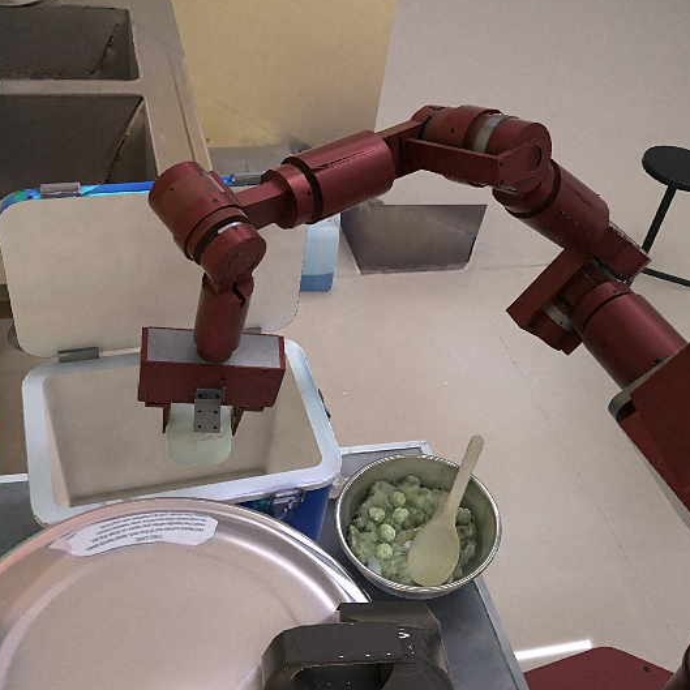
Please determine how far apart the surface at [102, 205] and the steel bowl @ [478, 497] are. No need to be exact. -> Around 62 centimetres
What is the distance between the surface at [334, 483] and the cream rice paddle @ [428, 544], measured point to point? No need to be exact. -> Around 16 centimetres
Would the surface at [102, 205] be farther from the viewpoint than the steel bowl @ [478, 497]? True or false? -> False
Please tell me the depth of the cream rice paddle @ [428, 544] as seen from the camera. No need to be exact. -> Around 114 centimetres
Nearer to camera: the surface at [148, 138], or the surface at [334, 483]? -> The surface at [334, 483]
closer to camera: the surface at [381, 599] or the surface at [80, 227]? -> The surface at [80, 227]
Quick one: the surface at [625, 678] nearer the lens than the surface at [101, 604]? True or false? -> False
